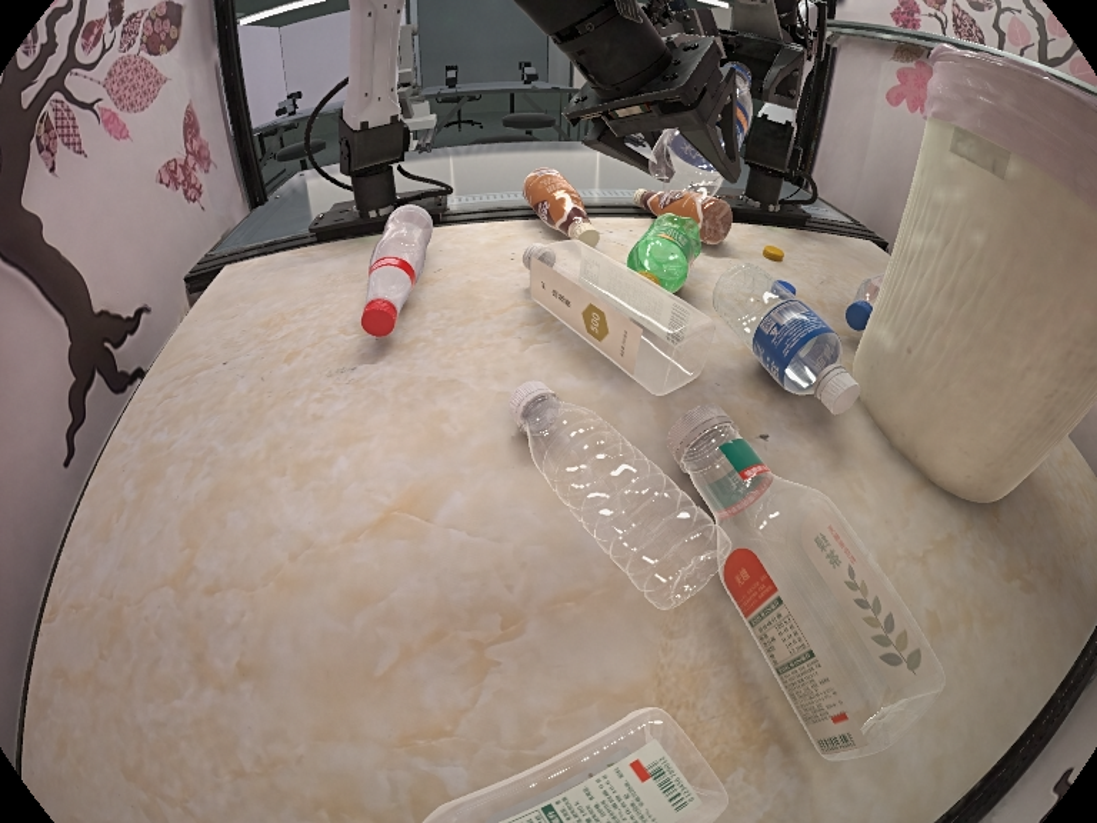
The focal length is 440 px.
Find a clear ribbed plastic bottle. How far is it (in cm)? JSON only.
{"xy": [639, 516], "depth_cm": 18.8}
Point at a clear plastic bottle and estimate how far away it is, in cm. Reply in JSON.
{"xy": [863, 655], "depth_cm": 12.9}
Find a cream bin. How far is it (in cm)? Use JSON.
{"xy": [969, 249], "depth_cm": 17.7}
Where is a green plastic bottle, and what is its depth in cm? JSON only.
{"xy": [670, 233], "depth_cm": 39.4}
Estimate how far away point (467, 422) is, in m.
0.297
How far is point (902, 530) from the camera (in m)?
0.231
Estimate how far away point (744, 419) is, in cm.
30.4
